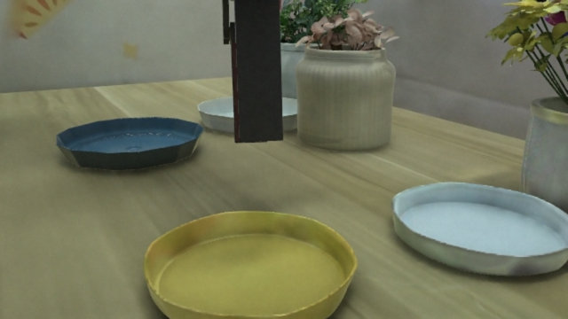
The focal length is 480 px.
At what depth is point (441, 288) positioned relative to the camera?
25.0 cm

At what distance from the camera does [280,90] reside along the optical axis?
252mm

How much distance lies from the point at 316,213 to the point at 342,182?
7.0 cm

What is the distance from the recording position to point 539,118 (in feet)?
1.072

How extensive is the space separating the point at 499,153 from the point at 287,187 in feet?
0.767

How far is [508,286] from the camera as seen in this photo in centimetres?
25.2

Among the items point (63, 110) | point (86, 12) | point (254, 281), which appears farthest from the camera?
point (86, 12)

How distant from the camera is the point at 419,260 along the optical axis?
0.278m

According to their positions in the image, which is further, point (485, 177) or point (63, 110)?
point (63, 110)

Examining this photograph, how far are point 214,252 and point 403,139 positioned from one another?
31.2 centimetres

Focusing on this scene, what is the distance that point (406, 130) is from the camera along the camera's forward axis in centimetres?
56.8

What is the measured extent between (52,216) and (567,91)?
0.373 metres

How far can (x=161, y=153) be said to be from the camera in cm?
42.5

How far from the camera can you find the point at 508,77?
0.552 meters

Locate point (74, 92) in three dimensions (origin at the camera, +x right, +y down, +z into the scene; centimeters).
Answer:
(-34.7, -11.1, 79.8)

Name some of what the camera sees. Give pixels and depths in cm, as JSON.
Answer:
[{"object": "blue saucer", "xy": [152, 135], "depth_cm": 53.2}, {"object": "cream pot", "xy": [361, 76], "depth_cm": 45.8}, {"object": "small white saucer", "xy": [432, 226], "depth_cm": 31.5}]

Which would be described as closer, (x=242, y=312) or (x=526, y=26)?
(x=242, y=312)

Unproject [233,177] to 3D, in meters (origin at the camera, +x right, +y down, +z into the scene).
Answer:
(-0.043, 0.015, 0.409)
